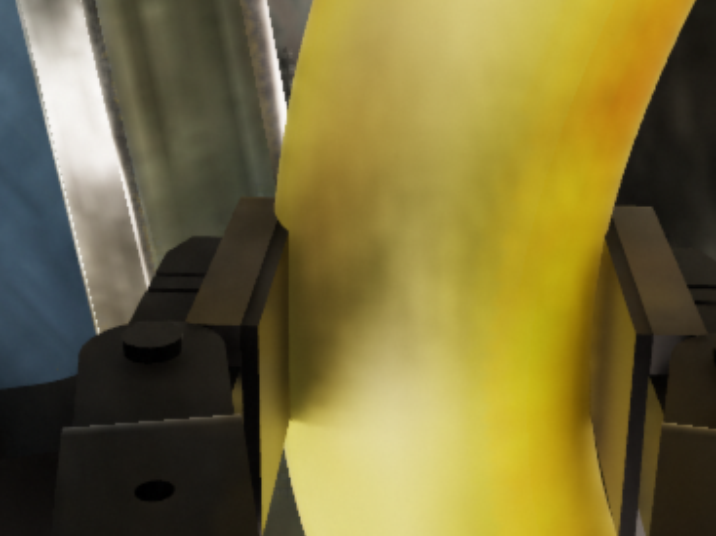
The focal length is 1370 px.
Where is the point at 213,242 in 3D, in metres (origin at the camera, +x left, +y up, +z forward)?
(0.016, 0.003, 0.153)

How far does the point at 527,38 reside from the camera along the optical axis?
124 millimetres

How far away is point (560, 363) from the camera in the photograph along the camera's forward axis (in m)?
0.144

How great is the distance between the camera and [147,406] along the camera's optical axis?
10.8cm

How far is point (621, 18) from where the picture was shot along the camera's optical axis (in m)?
0.125

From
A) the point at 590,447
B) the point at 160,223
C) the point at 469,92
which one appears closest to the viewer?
the point at 469,92

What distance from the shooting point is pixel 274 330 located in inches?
5.33

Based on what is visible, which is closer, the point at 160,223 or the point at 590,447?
the point at 590,447

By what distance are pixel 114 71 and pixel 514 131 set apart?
0.063 metres

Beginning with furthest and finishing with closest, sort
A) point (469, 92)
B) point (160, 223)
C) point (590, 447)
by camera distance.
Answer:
point (160, 223) > point (590, 447) > point (469, 92)

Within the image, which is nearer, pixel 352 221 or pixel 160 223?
pixel 352 221

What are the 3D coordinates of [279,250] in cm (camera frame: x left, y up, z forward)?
(0.8, 0.2, 14.0)

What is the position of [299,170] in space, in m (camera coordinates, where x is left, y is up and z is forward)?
(0.006, 0.010, 0.141)

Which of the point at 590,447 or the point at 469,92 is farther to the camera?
the point at 590,447

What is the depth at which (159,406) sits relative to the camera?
108mm

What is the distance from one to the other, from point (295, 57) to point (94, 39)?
26 mm

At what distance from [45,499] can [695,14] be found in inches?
3.78

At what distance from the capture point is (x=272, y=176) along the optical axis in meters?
0.187

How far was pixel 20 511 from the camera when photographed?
113 millimetres

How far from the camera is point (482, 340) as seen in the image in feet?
0.454

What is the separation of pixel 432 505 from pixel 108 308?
6.0 cm
